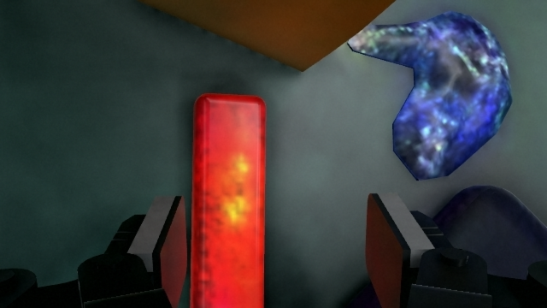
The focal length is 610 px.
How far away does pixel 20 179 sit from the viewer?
204mm

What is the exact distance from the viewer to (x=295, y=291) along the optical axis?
0.717ft

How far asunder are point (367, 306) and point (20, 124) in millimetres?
130

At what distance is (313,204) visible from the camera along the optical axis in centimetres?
22.1

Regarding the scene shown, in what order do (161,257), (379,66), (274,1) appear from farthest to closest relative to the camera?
(379,66)
(274,1)
(161,257)

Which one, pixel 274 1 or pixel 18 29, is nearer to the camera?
pixel 274 1

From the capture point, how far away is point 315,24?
0.166 meters

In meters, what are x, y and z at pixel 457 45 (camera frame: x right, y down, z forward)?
(0.068, -0.040, 0.227)

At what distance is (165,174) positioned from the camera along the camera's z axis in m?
0.212

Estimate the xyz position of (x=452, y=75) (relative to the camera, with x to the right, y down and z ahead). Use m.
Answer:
(0.066, -0.029, 0.225)

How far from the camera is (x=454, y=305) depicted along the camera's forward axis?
91 mm

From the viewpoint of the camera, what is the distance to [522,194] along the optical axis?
236 millimetres

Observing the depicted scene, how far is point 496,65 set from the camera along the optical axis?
22.9 cm

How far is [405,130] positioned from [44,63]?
0.129 metres

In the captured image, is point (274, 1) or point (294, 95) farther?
point (294, 95)

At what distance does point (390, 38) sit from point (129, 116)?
0.098 meters

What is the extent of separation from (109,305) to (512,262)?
15.7 cm

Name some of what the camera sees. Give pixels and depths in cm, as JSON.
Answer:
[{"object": "red bar", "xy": [232, 202], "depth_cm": 20.6}]
